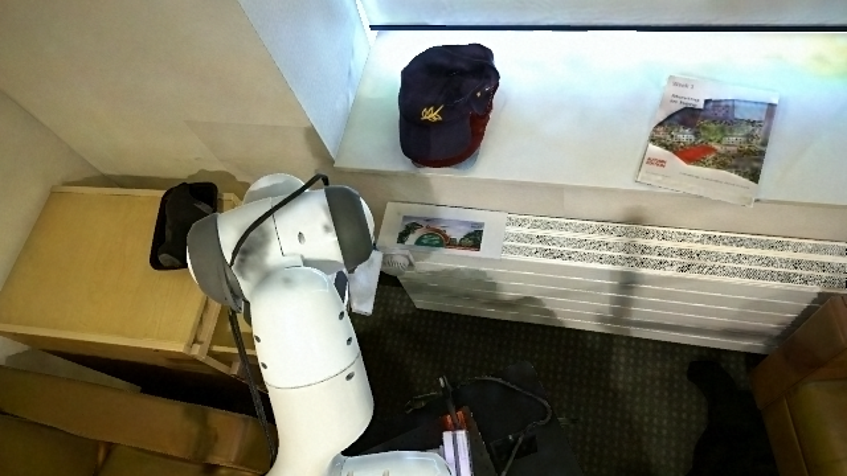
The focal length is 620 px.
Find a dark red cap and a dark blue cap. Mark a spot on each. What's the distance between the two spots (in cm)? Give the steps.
Dark red cap: at (481, 124), depth ≈ 134.2 cm
Dark blue cap: at (425, 95), depth ≈ 130.5 cm
Difference in the image plane ≈ 13.2 cm
Depth difference = 134.2 - 130.5 = 3.7 cm
Distance = √(difference in the image plane² + depth difference²) = √(13.2² + 3.7²) = 13.7 cm
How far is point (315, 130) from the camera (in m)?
1.331
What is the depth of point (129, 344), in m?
1.376
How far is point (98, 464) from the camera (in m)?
1.629
